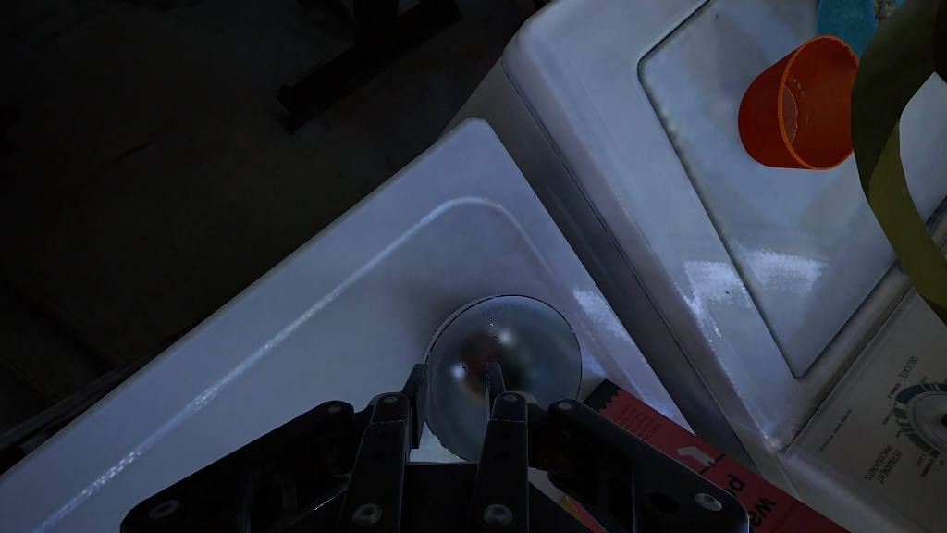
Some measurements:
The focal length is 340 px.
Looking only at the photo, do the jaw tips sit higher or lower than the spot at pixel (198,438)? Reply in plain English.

In the photo, the jaw tips appear higher than the spot at pixel (198,438).

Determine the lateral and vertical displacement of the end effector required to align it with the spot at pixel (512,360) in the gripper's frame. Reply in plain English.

Shift 4.2 centimeters right and 3.4 centimeters down.

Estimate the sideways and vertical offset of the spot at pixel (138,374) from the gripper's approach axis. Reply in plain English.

Go 20.7 centimeters left and 1.6 centimeters down.

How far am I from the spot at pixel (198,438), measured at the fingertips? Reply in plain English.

It's 20.1 centimeters.

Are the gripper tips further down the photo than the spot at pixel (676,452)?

No.

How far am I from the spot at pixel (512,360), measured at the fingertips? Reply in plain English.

It's 13.4 centimeters.

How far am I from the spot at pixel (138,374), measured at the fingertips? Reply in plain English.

It's 21.3 centimeters.

